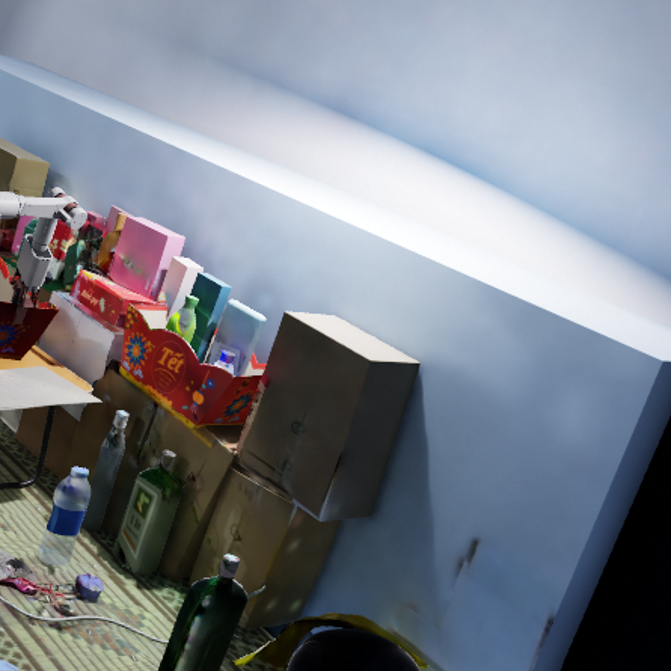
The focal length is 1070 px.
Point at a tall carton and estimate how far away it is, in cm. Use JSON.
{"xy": [358, 410], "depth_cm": 202.7}
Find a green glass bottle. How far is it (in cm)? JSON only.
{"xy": [208, 614], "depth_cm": 187.2}
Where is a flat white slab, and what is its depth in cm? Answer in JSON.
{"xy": [49, 391], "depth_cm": 237.3}
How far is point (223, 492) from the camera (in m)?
2.254
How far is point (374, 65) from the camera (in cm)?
281.3
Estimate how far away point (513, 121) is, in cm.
249.4
